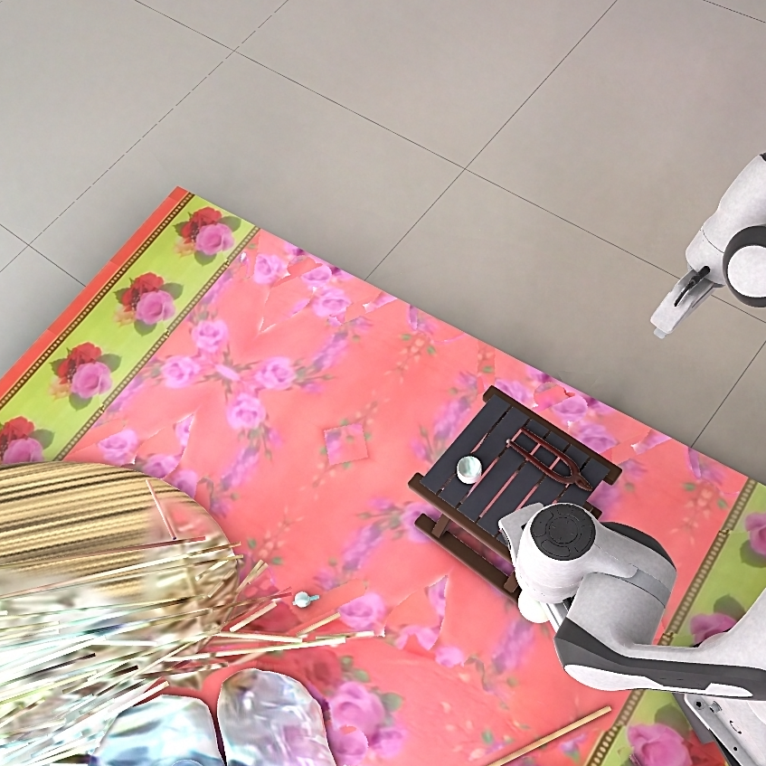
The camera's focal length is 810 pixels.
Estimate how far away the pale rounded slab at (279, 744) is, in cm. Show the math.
True size: about 18.3 cm
Edges: (226, 758), (325, 732)
Apparent size = sqrt((325 - 226)^2 + (758 - 732)^2) = 102 px
Distance = focal length * true size / apparent size = 810 * 18.3 / 102 = 145.3 cm
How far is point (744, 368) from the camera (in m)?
1.655
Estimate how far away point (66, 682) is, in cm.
150.4
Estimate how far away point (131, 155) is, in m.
2.147
